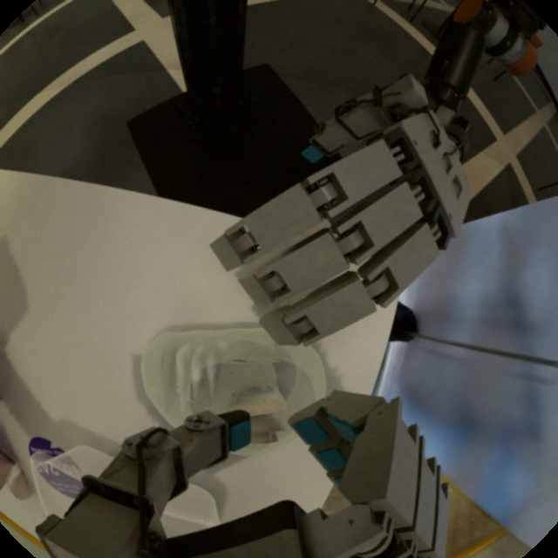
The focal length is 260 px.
Estimate, in the real 3D scene, the distance from the surface at (462, 126) to the white tea bag at pixel (262, 399). I need it in cm. A rough figure will do. Say it as you would aloud.
Answer:
forty-four centimetres
Where along the depth axis is the white tea bag at pixel (262, 399), counting from the camera in cm? A rough figure will do. Say it as you would aloud.
Answer:
twenty-one centimetres
What depth does the camera see the surface at (347, 419) at in cm? A rough figure will do. Say it as you would aloud.
Answer:
twelve centimetres
is the surface at (455, 59) closer than 11 centimetres to the camera
Answer:
no
As seen in the photo, which lies farther from the camera: the surface at (366, 442) or the surface at (272, 55)?
Answer:
the surface at (272, 55)
